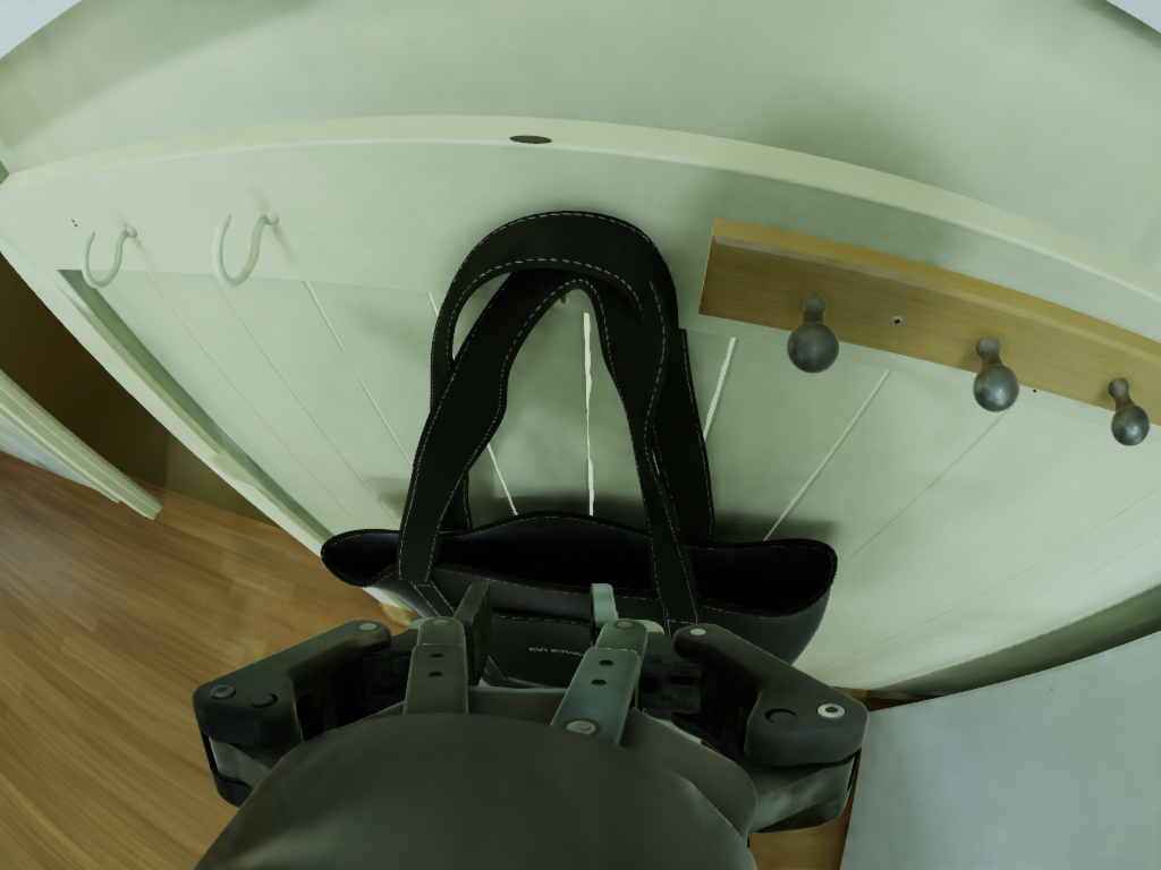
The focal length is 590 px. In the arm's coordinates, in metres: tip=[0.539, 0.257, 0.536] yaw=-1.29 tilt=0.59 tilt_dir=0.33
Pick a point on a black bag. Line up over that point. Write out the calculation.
Black bag: pixel (663, 415)
Where the gripper would land: (586, 706)
Offset right in the image ≈ 0.054 m
Offset up in the image ≈ 0.114 m
Image right, in the arm's axes = (cos(yaw), sin(yaw)) = (cos(-1.29), sin(-1.29)) = (0.277, -0.961)
Image up, in the arm's axes = (-sin(yaw), cos(yaw)) = (0.961, 0.277)
Move = offset right · image right + offset up · image up = 0.054 · (0.277, -0.961) + 0.114 · (0.961, 0.277) = (0.125, -0.020) m
Target = tip + move = (0.539, 0.257) + (0.125, -0.020) = (0.664, 0.237) m
Length of the move = √(0.125² + (-0.020)²) = 0.127 m
Lined up before the move (within 0.02 m)? 0.127 ≥ 0.02, so no
